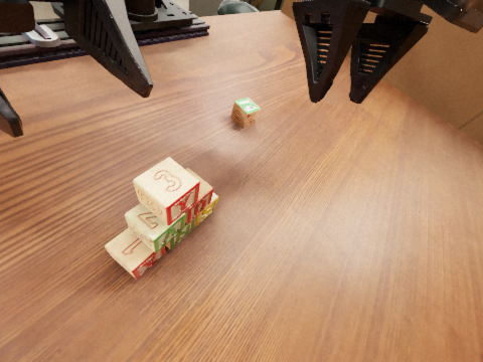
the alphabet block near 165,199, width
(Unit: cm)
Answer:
Around 3.8 centimeters.
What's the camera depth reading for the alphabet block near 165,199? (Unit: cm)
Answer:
Around 13.7 centimeters.
